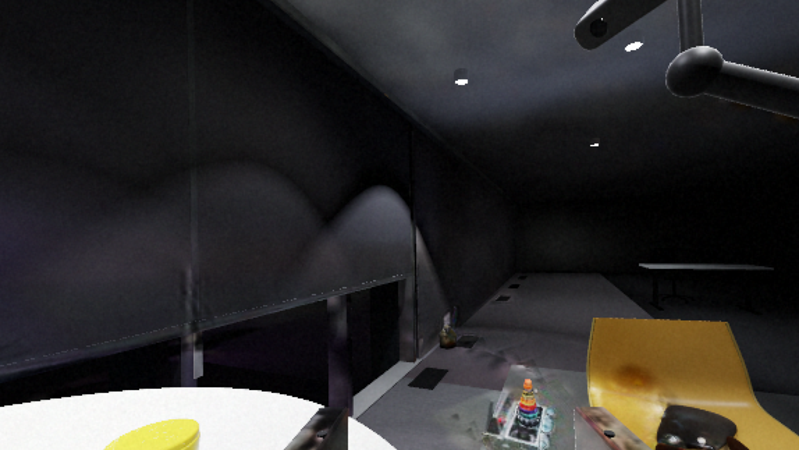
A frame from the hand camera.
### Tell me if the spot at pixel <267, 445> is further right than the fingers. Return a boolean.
False

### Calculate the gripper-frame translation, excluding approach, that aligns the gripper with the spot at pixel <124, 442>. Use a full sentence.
The in-plane displacement between the gripper axis and the spot at pixel <124, 442> amounts to 6.6 in left and 1.9 in down.

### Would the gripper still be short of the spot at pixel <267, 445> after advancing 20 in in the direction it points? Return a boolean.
False

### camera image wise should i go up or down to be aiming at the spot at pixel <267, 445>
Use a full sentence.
To aim directly at the spot at pixel <267, 445>, the end effector must shift, in its own camera frame, down.

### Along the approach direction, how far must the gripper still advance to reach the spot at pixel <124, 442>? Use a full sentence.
Measured along the approach axis, the fingertips are short of the spot at pixel <124, 442> by 3.5 in.

